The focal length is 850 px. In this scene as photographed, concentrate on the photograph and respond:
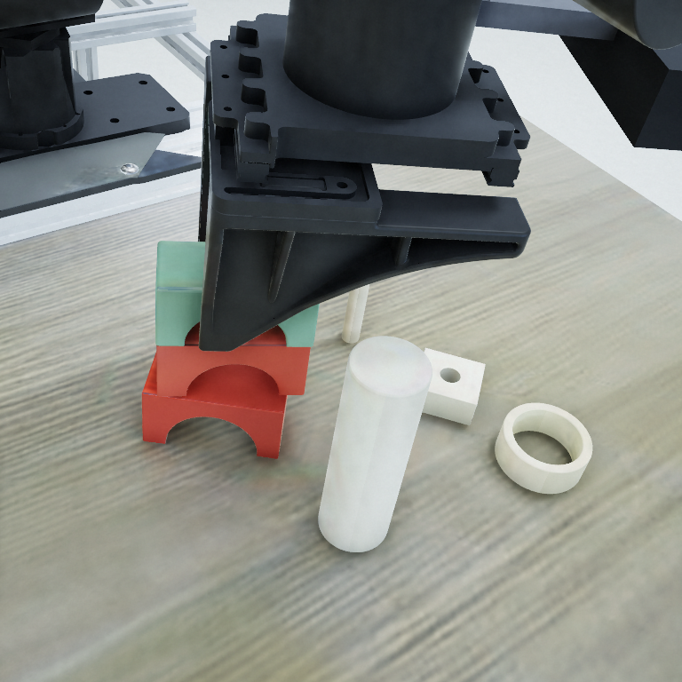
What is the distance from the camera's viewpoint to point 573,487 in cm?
37.7

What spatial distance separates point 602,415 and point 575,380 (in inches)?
0.95

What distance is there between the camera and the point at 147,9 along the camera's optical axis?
706 mm

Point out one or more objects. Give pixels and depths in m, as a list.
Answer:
- tall cylinder (369,459): 0.298 m
- thin wooden peg (348,335): 0.423 m
- wooden ring (523,463): 0.366 m

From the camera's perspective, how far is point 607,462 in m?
0.391

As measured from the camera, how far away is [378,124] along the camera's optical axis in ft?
0.830

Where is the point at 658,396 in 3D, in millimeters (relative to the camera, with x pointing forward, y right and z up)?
(428, 159, -28)

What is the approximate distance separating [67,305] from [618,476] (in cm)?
27.3

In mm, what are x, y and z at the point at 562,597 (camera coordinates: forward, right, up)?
(335, 87, -101)

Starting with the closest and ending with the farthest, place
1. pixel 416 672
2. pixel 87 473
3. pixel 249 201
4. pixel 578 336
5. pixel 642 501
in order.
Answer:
pixel 249 201 → pixel 416 672 → pixel 87 473 → pixel 642 501 → pixel 578 336

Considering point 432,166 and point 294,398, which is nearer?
point 432,166

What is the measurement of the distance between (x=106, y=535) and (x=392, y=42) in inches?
8.28

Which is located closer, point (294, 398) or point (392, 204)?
point (392, 204)

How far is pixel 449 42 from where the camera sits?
24.6 centimetres

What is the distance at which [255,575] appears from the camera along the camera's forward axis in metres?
0.324

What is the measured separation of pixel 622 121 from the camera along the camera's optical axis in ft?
0.856

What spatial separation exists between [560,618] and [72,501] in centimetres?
19.6

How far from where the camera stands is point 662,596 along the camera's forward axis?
34.2cm
